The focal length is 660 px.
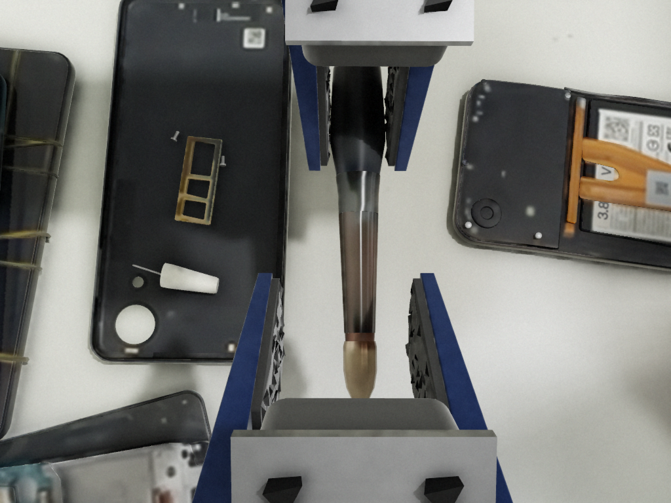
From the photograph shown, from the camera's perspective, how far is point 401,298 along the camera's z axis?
0.28 m

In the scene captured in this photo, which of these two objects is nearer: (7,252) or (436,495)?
(436,495)

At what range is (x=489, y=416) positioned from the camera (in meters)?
0.27

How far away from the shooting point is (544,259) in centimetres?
27.8

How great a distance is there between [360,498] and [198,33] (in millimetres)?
267

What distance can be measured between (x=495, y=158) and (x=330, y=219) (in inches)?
2.93

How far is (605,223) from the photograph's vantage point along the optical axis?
10.73 inches

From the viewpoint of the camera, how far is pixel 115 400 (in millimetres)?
267

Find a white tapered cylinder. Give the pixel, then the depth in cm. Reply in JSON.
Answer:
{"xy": [187, 278], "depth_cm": 26.6}

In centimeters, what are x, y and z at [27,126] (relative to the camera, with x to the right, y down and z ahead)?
(-13.0, -5.3, 27.7)

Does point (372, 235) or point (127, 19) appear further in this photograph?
point (127, 19)

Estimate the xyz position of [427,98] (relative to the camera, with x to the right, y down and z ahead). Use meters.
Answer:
(0.041, -0.068, 0.292)

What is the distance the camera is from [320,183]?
0.28 metres

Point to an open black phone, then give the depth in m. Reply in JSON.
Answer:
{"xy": [519, 190], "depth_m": 0.275}

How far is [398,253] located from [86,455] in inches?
5.90

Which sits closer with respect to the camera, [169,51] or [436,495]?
[436,495]

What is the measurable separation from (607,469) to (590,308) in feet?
0.21

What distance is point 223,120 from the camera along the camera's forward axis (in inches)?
11.32

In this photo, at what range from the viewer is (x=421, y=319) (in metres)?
0.16
